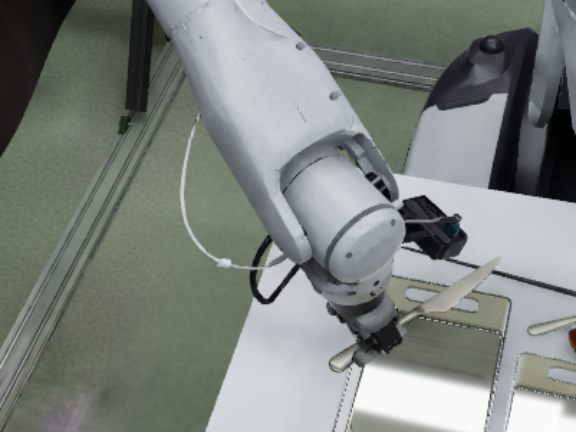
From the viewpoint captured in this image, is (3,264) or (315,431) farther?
(3,264)

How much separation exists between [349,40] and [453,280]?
4.197 ft

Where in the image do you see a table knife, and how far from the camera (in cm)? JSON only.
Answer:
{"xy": [438, 300], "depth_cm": 106.8}

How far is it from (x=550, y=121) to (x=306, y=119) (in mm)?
901

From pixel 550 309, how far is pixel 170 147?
121.7cm

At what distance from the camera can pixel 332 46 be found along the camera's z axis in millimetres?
2363

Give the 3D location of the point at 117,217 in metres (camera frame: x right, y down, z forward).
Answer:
(-0.366, 0.003, 2.119)

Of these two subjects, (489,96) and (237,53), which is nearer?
(237,53)

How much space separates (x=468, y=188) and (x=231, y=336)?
2.512ft

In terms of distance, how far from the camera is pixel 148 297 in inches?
78.45

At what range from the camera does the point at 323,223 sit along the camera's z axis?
0.79m

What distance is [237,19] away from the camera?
0.79 metres

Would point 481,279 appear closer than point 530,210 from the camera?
Yes

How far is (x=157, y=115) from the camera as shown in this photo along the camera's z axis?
2.26 m

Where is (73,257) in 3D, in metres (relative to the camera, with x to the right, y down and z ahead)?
(-0.442, 0.086, 2.037)

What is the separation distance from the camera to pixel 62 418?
184.0 cm

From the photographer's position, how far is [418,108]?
7.410 ft

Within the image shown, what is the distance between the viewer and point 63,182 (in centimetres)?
218.5
